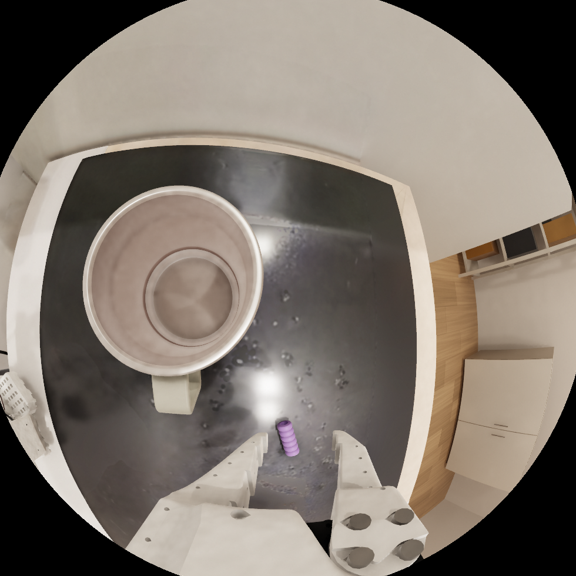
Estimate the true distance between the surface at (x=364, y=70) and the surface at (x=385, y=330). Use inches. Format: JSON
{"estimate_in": 11.1}
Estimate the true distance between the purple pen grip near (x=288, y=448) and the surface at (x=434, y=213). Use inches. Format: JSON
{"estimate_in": 19.9}
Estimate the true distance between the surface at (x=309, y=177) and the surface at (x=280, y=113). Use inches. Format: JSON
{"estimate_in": 3.4}
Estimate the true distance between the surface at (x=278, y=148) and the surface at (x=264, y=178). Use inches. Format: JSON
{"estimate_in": 2.4}
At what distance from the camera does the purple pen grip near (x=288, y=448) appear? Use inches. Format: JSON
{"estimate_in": 6.1}
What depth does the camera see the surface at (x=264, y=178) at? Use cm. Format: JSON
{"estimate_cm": 21.1}
